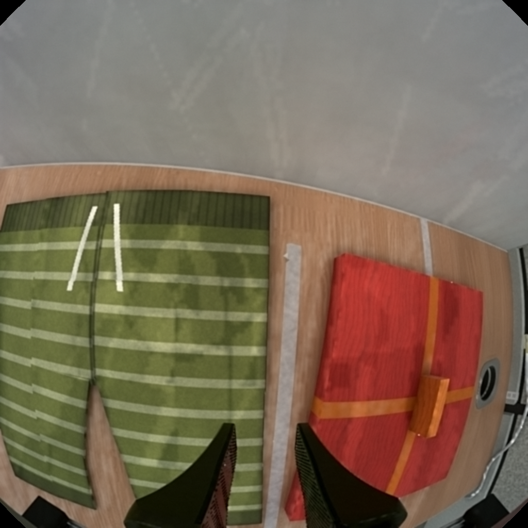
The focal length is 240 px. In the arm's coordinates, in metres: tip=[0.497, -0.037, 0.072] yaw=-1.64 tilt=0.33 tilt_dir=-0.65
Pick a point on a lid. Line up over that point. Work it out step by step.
Lid: pixel (432, 341)
Going straight down, the gripper lands at: (249, 396)
Error right in the picture ≈ 0.172 m
Error up in the picture ≈ 0.031 m
Picture right, in the arm's axes = (cos(yaw), sin(yaw)) = (cos(-1.64), sin(-1.64)) = (-0.069, -0.998)
Picture up, in the arm's axes = (-sin(yaw), cos(yaw)) = (0.998, -0.069)
Move = error right · picture right + error up · picture up = 0.172 · (-0.069, -0.998) + 0.031 · (0.998, -0.069) = (0.019, -0.174) m
Target = tip + move = (0.497, -0.037) + (0.019, -0.174) = (0.516, -0.211) m
Length of the move = √(0.019² + (-0.174)²) = 0.175 m
Lined up to begin with (within 0.02 m)? 0.175 ≥ 0.02, so no
